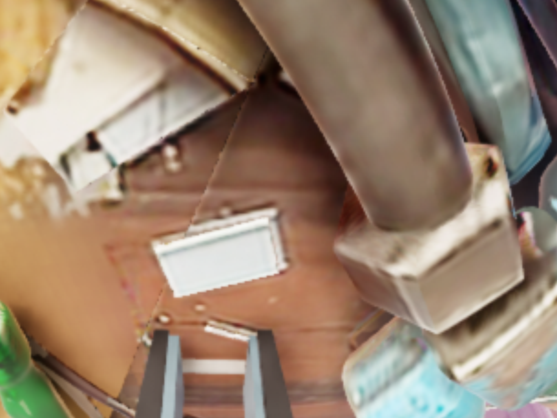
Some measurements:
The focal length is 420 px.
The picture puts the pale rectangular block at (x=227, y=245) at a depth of 3.8 in.
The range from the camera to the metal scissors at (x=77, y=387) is 4.5 in.
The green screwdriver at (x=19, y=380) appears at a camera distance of 3.5 in.
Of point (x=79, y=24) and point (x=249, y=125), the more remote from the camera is point (x=249, y=125).
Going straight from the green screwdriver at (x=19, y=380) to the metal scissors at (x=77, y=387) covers 1.1 in.
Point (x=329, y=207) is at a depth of 3.9 in.
